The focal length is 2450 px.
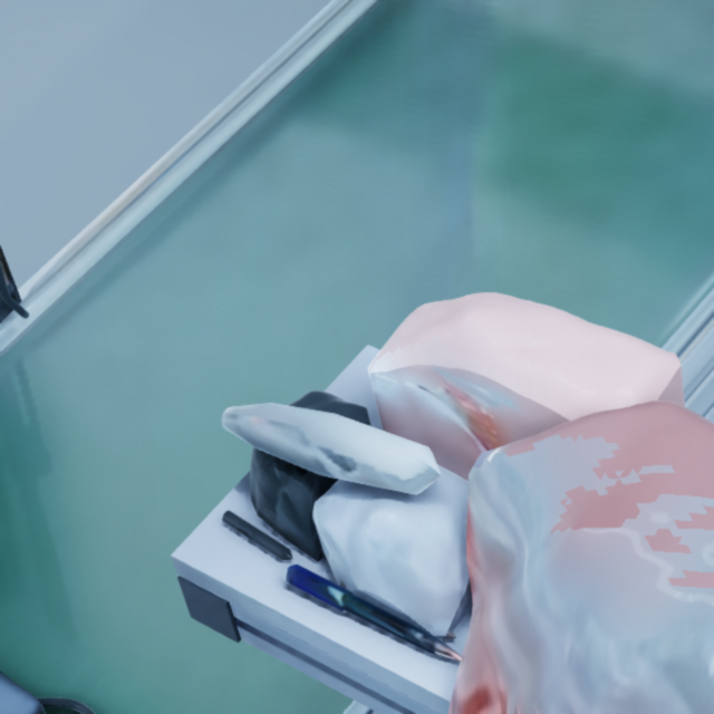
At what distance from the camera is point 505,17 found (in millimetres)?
2369

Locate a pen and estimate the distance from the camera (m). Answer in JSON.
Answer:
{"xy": [280, 552], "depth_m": 1.468}

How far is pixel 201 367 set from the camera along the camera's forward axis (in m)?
2.104

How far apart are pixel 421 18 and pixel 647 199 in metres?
0.356

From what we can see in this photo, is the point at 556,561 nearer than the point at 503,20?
Yes

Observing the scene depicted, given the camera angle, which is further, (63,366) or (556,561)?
(63,366)

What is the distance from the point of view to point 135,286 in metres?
2.190

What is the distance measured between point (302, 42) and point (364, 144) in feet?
0.549

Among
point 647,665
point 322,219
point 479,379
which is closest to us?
point 647,665

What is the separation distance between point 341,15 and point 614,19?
0.270 m

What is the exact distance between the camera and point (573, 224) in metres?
2.152

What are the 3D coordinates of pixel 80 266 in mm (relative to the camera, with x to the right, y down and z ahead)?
(-249, -82, 2213)

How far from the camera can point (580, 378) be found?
1.365m

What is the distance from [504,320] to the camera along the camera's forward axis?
4.577ft

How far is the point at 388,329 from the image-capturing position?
2.099 metres

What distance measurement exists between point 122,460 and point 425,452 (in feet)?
2.255

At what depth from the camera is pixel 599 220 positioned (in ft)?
7.055

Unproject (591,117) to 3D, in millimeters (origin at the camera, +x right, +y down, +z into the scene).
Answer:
(215, -219, 2246)
